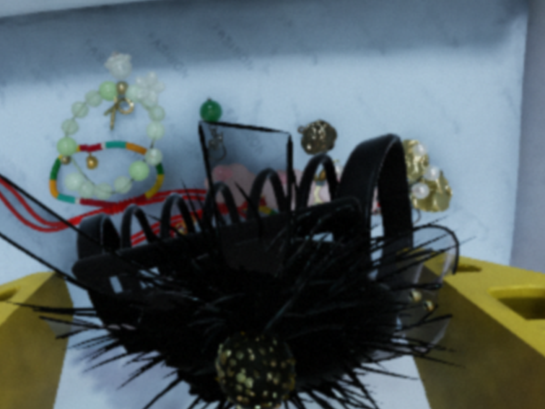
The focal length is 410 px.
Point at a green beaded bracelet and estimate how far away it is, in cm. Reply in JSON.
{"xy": [142, 90], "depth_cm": 16.9}
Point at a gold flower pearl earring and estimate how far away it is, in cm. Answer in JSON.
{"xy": [440, 201], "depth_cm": 16.8}
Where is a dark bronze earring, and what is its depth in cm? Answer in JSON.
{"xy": [313, 139], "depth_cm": 16.9}
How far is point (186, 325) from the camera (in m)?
0.07
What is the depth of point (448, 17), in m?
0.16
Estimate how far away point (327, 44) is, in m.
0.17
